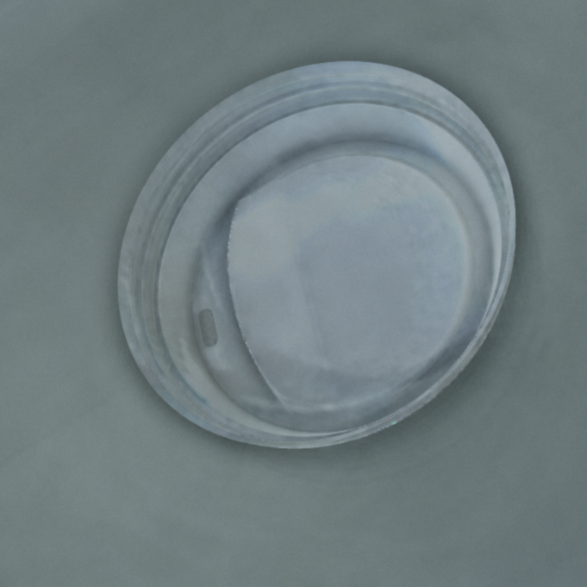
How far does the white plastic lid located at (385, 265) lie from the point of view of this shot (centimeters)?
31.4 centimetres
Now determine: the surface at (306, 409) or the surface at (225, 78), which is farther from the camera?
the surface at (225, 78)
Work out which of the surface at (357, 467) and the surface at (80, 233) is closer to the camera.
the surface at (357, 467)
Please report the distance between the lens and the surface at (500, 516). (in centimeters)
28.4 centimetres
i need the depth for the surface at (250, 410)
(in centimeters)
31.4 centimetres
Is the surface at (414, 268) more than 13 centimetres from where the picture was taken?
yes
